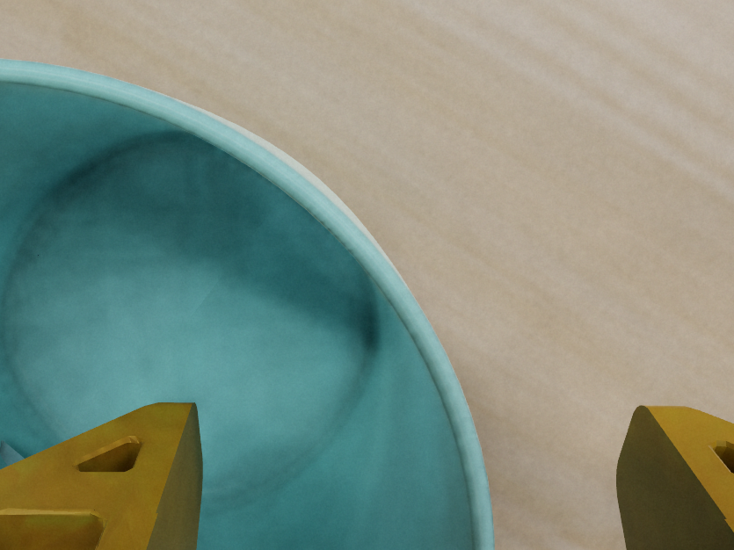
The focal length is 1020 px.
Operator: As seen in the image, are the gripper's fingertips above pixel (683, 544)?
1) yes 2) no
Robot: 1) yes
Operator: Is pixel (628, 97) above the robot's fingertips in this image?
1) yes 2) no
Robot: 1) yes
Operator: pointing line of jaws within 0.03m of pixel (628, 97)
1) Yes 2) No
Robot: 2) No
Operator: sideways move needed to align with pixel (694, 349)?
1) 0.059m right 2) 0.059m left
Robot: 1) 0.059m right
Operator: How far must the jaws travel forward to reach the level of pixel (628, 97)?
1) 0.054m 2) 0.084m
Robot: 2) 0.084m
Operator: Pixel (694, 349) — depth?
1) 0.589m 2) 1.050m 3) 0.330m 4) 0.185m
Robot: 4) 0.185m
